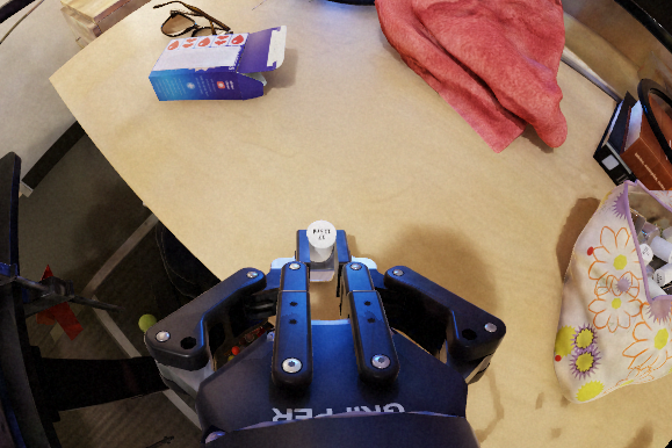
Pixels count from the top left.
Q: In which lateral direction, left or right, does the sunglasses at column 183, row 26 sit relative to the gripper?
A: Left.
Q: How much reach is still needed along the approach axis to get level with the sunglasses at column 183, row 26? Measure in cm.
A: 29.3 cm or so.
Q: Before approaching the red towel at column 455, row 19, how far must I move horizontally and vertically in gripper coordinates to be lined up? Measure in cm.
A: You'd move 15.1 cm to the right and 17.1 cm up.
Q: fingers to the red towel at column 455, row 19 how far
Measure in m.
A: I estimate 0.274 m.
